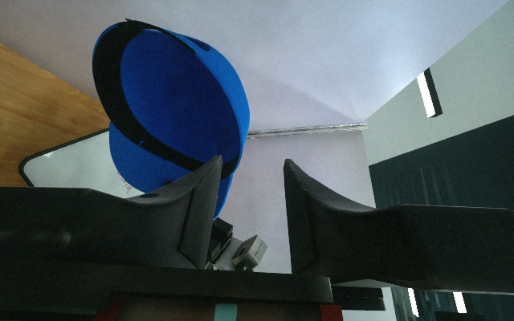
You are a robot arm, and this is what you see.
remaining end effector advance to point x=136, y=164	7.1cm
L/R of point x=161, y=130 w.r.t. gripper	left
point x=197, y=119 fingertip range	20.3cm
